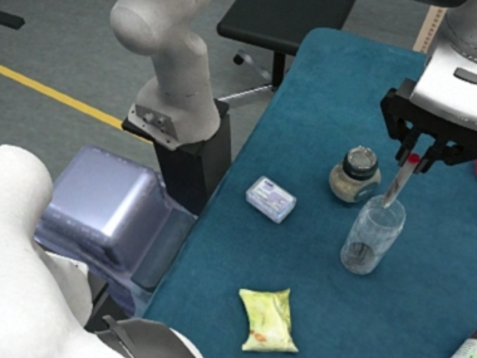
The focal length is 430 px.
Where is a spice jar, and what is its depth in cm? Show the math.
Position in the image: (342, 190)
Opposite edges: (329, 176), (375, 188)
Apparent span = √((375 − 329)² + (188 − 176)²) = 48 px
True span ≈ 9.1 cm
Depth = focal length × true span / apparent span = 430 × 9.1 / 48 = 81.5 cm
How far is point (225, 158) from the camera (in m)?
1.142
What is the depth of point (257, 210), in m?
0.888
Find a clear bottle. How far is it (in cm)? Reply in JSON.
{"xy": [367, 244], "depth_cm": 69.3}
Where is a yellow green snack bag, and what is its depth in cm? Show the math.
Position in the image: (273, 307)
Opposite edges: (267, 292), (270, 351)
Apparent span = √((270 − 267)² + (351 − 292)²) = 59 px
True span ≈ 9.8 cm
Depth = focal length × true span / apparent span = 430 × 9.8 / 59 = 71.4 cm
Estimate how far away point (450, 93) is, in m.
0.358
